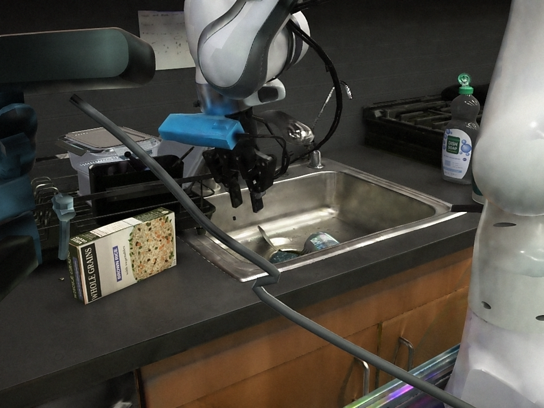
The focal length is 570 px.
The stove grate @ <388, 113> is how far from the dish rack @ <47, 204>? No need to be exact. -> 101 centimetres
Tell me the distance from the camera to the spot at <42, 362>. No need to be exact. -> 70 centimetres
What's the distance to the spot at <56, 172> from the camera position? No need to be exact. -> 123 centimetres
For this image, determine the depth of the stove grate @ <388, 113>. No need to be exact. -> 160 centimetres
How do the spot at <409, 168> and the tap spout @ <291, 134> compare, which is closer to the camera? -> the tap spout @ <291, 134>
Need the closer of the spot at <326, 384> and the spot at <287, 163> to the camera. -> the spot at <287, 163>
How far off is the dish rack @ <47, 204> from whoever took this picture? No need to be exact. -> 88 centimetres
